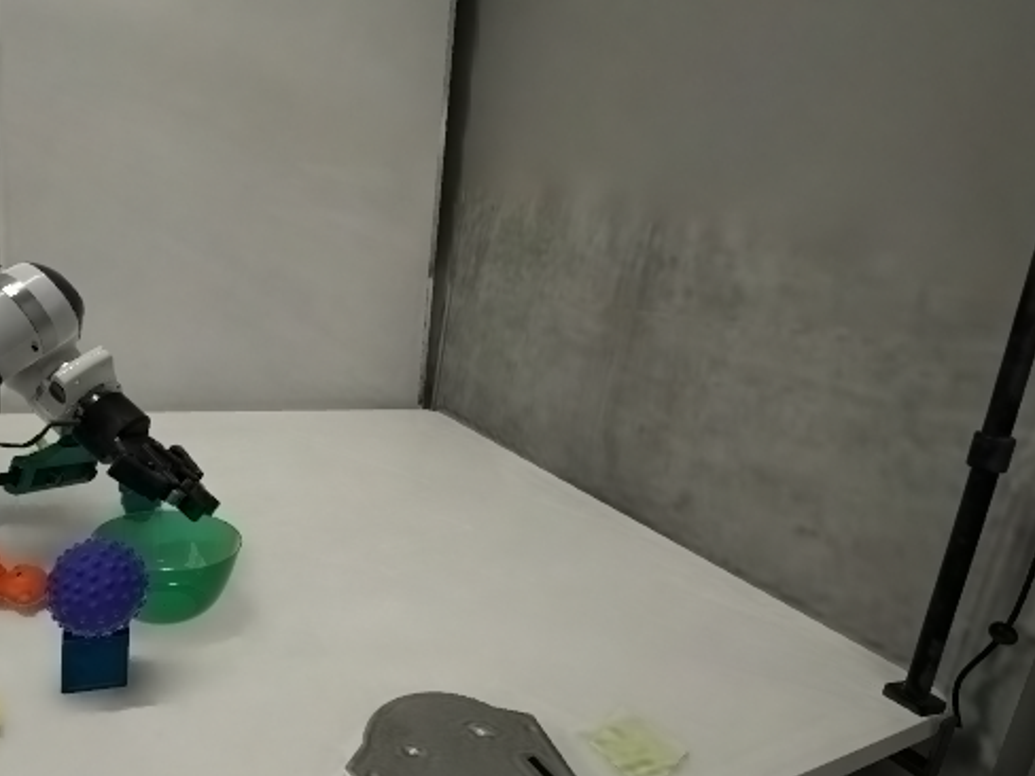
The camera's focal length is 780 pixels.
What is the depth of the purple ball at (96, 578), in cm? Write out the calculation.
Physical size: about 8.1 cm
Edge pixels: (92, 540), (104, 635)
Size in pixels = sqrt((104 - 92)^2 + (635 - 540)^2) = 96 px
Depth = focal length * physical size / size in pixels = 780 * 8.1 / 96 = 65.8 cm
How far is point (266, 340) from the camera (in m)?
1.603
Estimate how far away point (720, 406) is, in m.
1.165
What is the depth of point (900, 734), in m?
0.813
